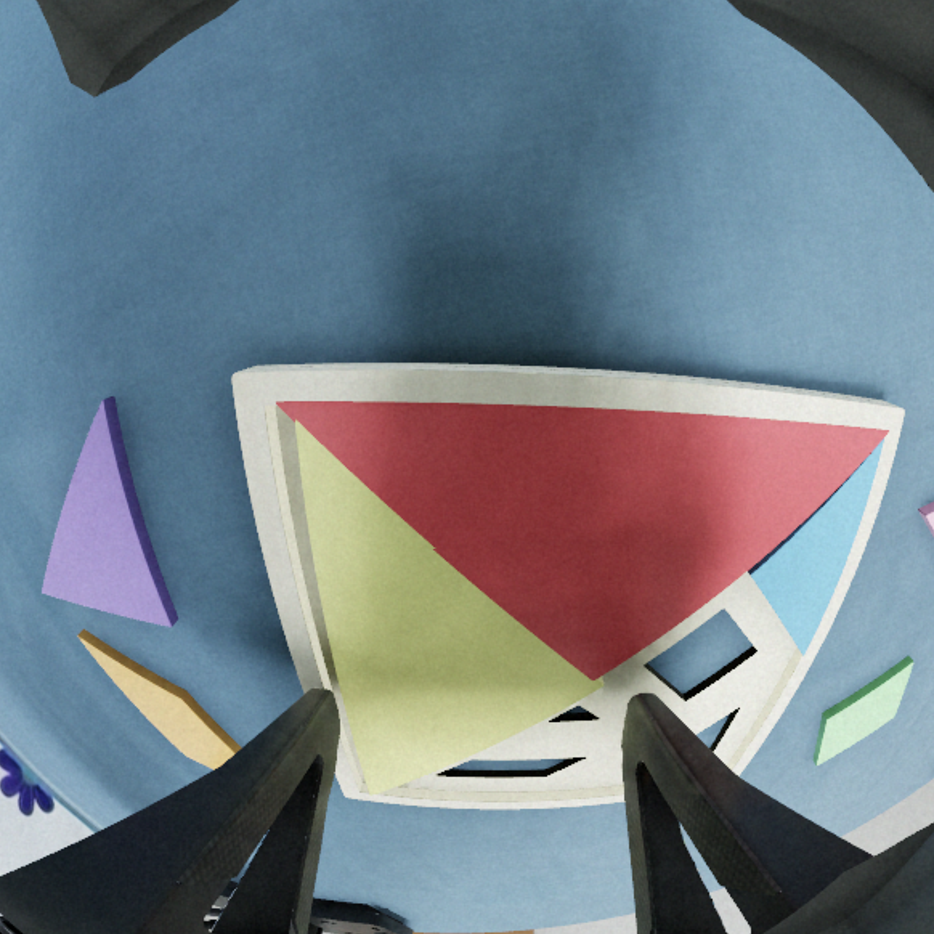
Q1. In a straight line, how far is the point at [820, 231] from the fingertips? Measure in inches. Tell me briefly.
A1. I estimate 4.8 inches.

Q2. Does the extended centerline of the gripper come within 2 inches of the point at [923, 507]?
A2. No

Q3. How much do the fingers need to go left or right to get in line with the point at [395, 101]? Measure in inches. Tell me briefly.
A3. 0.6 inches to the left.

Q4. How far ahead of the fingertips, in the direction they point, is the point at [395, 101]? Measure in inches. Tell me briefly.
A4. Approximately 0.5 inches.

Q5. In the gripper's camera frame: up or down to point at the point at [395, 101]? Use a full sentence.
A5. It has to go up to point at the point at [395, 101].

Q6. depth from camera for the point at [923, 507]
Measure in inches. Tell me briefly.
A6. 3.2 inches from the camera.

